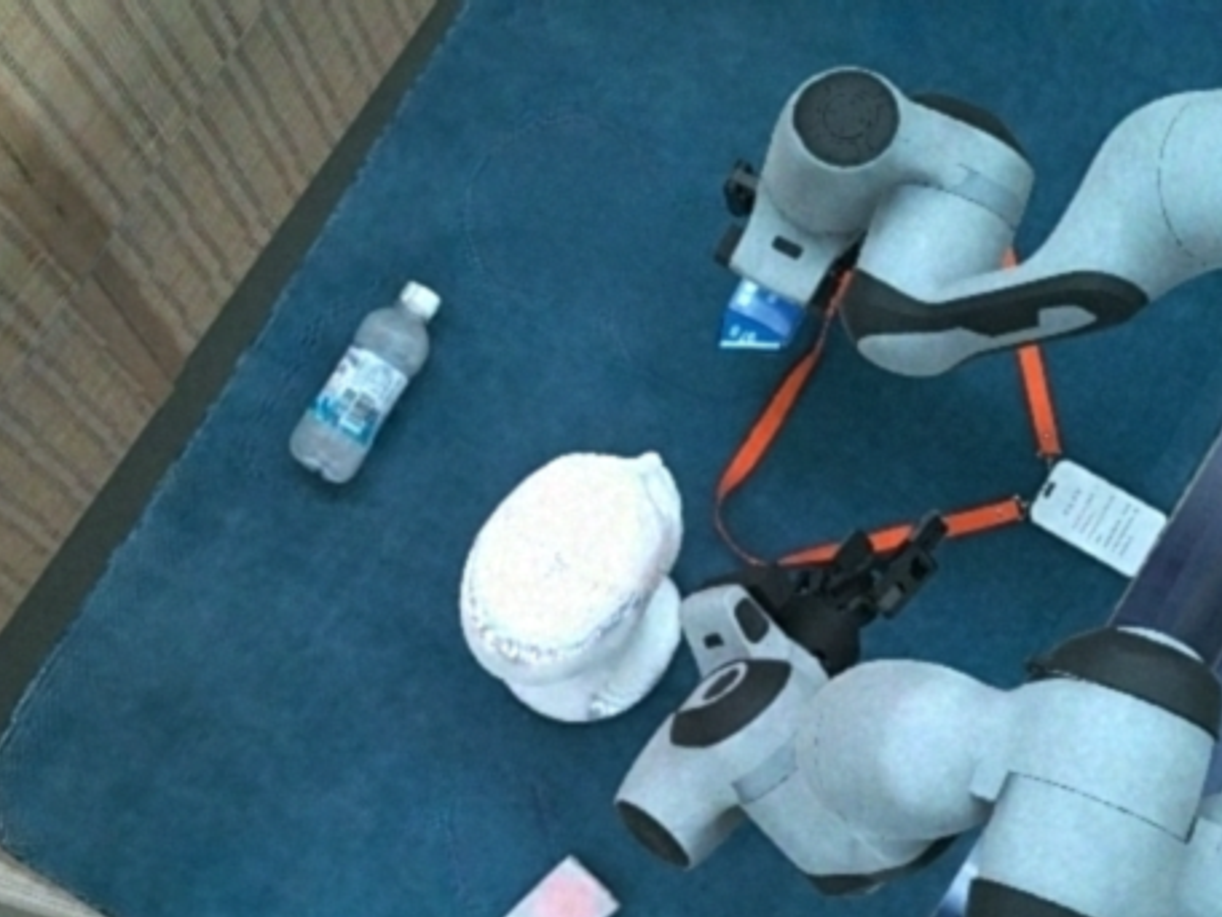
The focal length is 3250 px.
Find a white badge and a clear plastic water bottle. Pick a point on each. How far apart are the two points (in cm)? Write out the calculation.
White badge: pixel (1126, 521), depth ≈ 257.7 cm
Clear plastic water bottle: pixel (384, 349), depth ≈ 257.5 cm
Offset in the image plane ≈ 60.4 cm
Depth offset = 257.7 − 257.5 = 0.2 cm
Distance = √(offset in the image plane² + depth offset²) = √(60.4² + 0.2²) = 60.4 cm
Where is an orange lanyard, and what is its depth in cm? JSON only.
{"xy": [775, 411], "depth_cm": 260.4}
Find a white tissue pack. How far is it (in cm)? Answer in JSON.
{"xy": [572, 894], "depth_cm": 253.7}
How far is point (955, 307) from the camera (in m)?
2.14
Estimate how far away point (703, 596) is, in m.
2.33
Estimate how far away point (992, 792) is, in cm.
189.2
